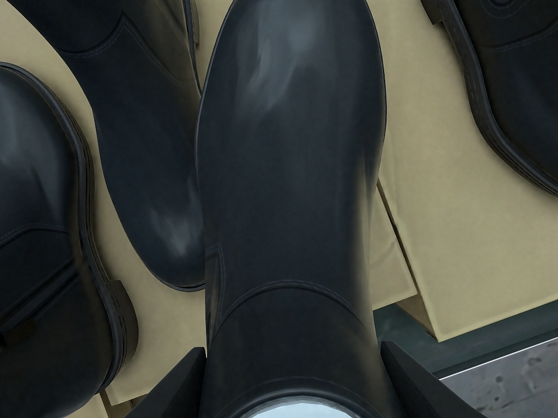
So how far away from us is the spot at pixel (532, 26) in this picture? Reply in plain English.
It's roughly 222 millimeters from the lens.
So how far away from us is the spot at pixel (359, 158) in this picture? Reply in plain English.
It's roughly 153 millimeters from the lens.
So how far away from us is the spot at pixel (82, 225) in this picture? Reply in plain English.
It's roughly 275 millimeters from the lens.
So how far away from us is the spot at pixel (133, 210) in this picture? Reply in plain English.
It's roughly 249 millimeters from the lens.
